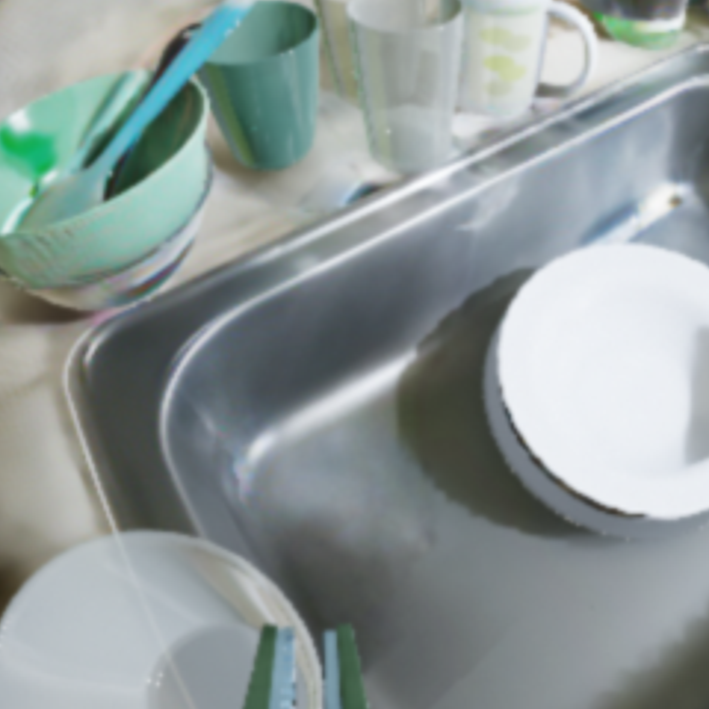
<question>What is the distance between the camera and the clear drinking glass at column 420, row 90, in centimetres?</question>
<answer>About 33 centimetres.</answer>
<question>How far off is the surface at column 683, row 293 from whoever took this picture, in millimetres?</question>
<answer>412 millimetres.</answer>
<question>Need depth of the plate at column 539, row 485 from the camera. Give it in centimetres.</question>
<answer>The plate at column 539, row 485 sits about 37 centimetres away.</answer>
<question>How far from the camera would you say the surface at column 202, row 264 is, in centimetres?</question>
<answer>37 centimetres from the camera.</answer>
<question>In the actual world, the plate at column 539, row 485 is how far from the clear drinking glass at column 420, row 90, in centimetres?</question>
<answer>My estimate is 25 centimetres.</answer>
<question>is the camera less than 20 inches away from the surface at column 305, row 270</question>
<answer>yes</answer>
